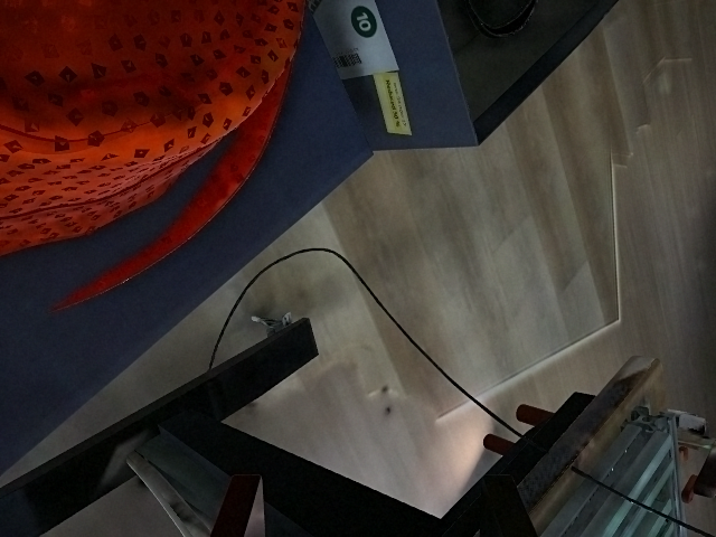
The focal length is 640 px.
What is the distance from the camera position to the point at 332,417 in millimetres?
1313

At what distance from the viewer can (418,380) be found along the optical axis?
4.942 feet

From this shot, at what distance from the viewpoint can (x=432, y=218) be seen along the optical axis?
59.86 inches

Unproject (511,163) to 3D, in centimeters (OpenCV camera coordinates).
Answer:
(42.0, -28.6, 175.8)

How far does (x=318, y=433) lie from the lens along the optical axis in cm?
128.6

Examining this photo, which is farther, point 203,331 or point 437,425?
point 437,425

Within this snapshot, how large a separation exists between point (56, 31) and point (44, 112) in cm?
2.5

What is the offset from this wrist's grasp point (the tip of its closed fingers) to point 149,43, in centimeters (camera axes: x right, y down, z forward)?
(-7.0, -13.3, 4.0)

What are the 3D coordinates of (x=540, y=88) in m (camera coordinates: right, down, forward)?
(0.527, -0.517, 1.853)

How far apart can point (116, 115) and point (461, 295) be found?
1469 millimetres

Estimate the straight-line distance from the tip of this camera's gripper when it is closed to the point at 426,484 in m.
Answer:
1.46

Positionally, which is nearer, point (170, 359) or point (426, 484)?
point (170, 359)

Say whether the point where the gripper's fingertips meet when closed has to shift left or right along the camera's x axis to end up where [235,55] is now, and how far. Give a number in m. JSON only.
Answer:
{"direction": "left", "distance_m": 0.047}

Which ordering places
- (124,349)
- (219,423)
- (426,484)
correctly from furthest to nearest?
(426,484)
(219,423)
(124,349)

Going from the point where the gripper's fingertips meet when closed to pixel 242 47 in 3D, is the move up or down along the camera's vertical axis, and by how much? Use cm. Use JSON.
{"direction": "up", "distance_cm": 14.0}

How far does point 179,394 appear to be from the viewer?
2.959 feet

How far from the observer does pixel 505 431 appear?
178.2cm

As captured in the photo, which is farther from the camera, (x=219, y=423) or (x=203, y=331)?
(x=203, y=331)

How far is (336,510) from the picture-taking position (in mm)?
602

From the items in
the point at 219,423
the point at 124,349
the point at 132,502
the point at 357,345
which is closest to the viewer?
the point at 124,349

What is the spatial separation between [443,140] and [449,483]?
136.1 centimetres

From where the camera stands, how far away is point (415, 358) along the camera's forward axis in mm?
1495

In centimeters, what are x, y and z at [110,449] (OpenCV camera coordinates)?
(-31.9, 23.2, 82.7)

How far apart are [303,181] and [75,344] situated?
0.488ft

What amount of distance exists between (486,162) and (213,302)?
2.880 ft

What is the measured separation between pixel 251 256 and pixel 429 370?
4.070 feet

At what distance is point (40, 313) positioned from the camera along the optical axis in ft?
0.87
